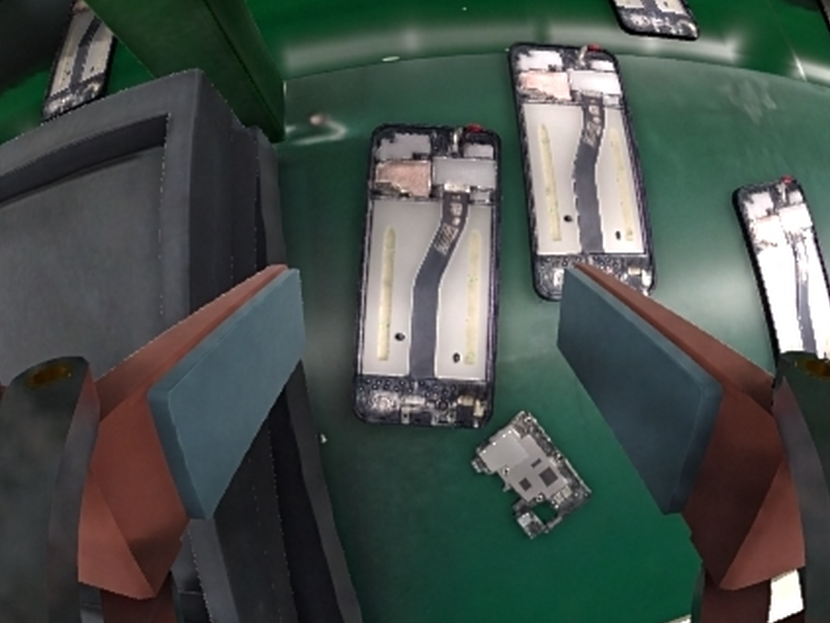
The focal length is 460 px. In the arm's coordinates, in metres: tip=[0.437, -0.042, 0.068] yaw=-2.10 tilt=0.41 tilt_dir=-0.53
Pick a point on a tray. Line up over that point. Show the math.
Tray: at (304, 543)
Spot straight below the gripper: (428, 329)
Error right in the picture ≈ -0.062 m
Error up in the picture ≈ -0.108 m
Picture right, in the arm's axes = (cos(yaw), sin(yaw)) = (cos(-2.10), sin(-2.10)) = (-0.505, -0.863)
Picture up, in the arm's axes = (-sin(yaw), cos(yaw)) = (0.863, -0.505)
Move = error right × picture right + error up × picture up = -0.062 × (-0.505, -0.863) + (-0.108) × (0.863, -0.505) = (-0.062, 0.108) m
Target = tip + move = (0.437, -0.042) + (-0.062, 0.108) = (0.375, 0.066) m
Distance to move = √((-0.062)² + 0.108²) = 0.125 m
Already lined up (within 0.02 m)? 0.125 ≥ 0.02, so no
